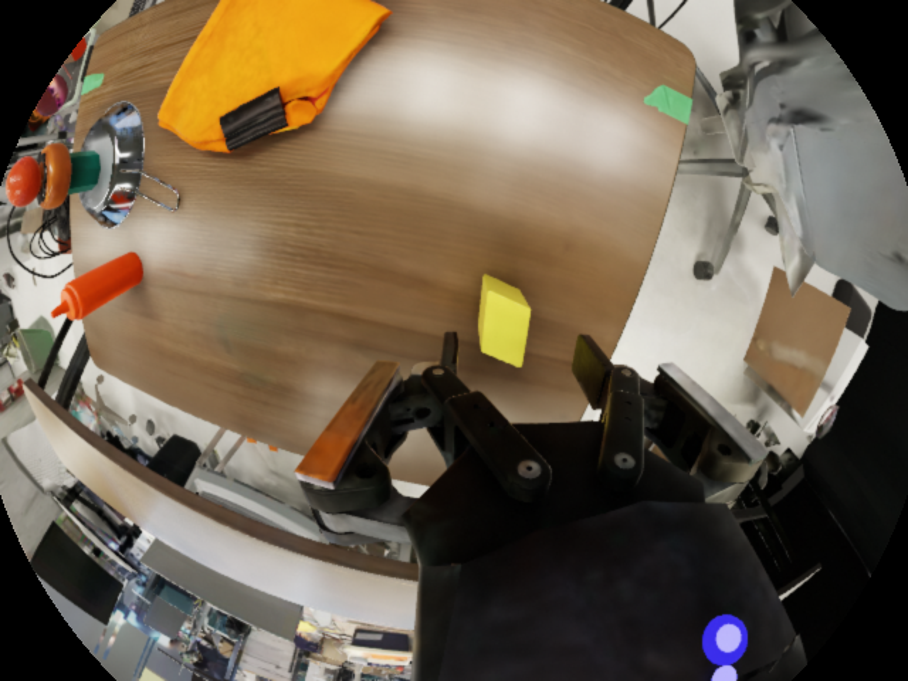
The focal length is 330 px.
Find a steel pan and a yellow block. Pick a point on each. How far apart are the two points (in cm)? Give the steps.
Steel pan: pixel (119, 199), depth ≈ 17.4 cm
Yellow block: pixel (504, 300), depth ≈ 18.5 cm
Offset in the image plane ≈ 35.9 cm
Depth offset = 18.5 − 17.4 = 1.1 cm
Straight-line distance = √(offset in the image plane² + depth offset²) = √(35.9² + 1.1²) = 35.9 cm
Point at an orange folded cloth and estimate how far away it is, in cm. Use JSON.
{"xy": [292, 57], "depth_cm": 13.8}
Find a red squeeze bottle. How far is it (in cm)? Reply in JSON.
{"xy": [104, 287], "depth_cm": 16.6}
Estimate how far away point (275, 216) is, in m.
0.203
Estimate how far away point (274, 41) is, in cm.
13.0
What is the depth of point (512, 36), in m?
0.148
